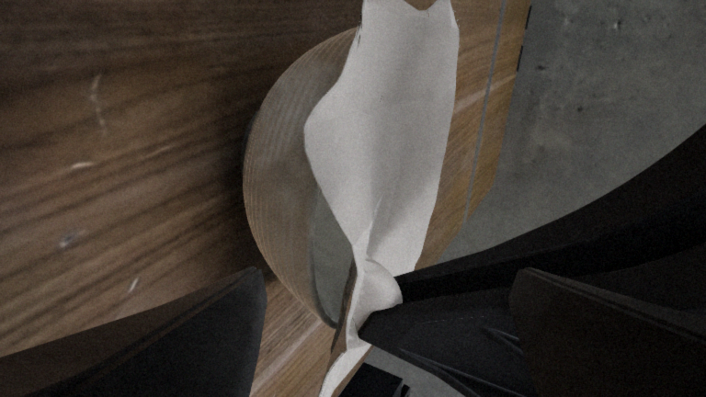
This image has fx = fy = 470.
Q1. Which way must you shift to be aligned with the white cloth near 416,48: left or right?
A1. Right.

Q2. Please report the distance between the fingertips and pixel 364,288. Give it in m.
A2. 0.031 metres.

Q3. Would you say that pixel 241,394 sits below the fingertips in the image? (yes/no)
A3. Yes.

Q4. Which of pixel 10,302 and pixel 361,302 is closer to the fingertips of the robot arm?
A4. Pixel 361,302.

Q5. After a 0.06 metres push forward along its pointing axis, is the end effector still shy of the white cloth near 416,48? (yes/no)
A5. Yes.

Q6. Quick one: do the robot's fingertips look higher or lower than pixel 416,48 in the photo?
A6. Lower.

